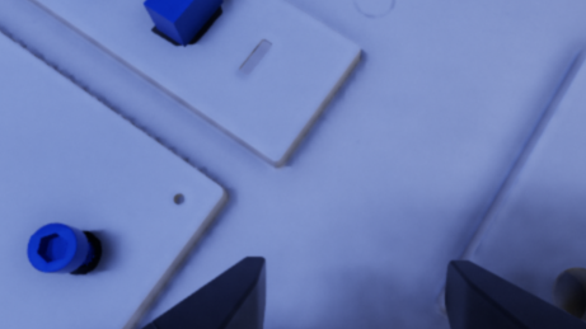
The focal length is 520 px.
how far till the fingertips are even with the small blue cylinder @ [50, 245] 0.032 m along the approach axis.
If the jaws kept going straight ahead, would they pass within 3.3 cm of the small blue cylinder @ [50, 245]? No
